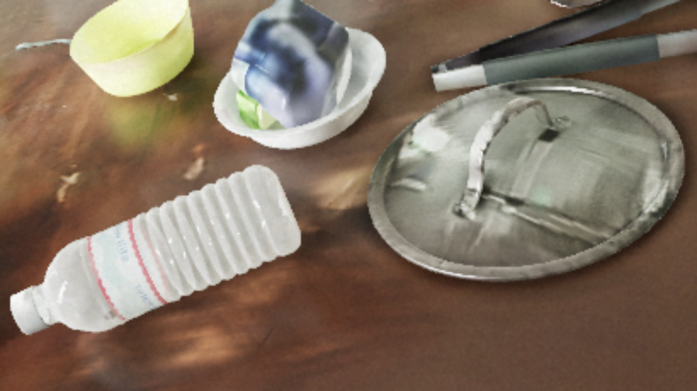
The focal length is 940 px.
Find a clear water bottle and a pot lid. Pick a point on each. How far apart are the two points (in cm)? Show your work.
Clear water bottle: pixel (147, 259), depth ≈ 60.0 cm
Pot lid: pixel (541, 186), depth ≈ 57.9 cm
Offset in the image plane ≈ 24.8 cm
Depth offset = 60.0 − 57.9 = 2.1 cm
Total distance = √(offset in the image plane² + depth offset²) = √(24.8² + 2.1²) = 24.9 cm
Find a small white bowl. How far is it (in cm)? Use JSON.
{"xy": [362, 82], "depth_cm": 73.5}
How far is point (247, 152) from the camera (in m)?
0.74
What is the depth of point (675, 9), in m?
0.67
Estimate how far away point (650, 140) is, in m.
0.58
